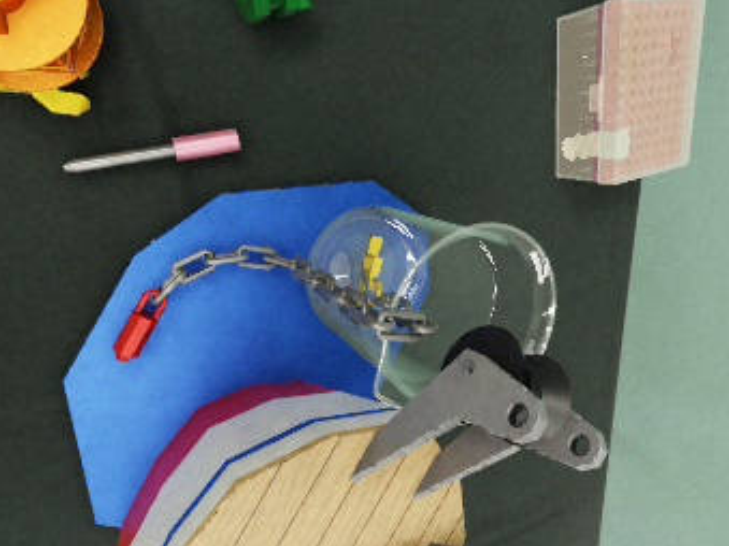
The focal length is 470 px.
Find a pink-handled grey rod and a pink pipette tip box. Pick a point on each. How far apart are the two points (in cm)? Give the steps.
Pink-handled grey rod: pixel (186, 151), depth ~ 23.6 cm
Pink pipette tip box: pixel (639, 46), depth ~ 30.0 cm
Difference across the image ~ 27.8 cm
Depth difference = 30.0 - 23.6 = 6.4 cm
Distance = sqrt(difference across the image**2 + depth difference**2) = sqrt(27.8**2 + 6.4**2) = 28.5 cm
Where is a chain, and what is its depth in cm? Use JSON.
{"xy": [422, 327], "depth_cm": 18.5}
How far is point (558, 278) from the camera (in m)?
0.400
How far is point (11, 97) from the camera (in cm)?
21.0
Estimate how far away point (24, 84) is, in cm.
19.5
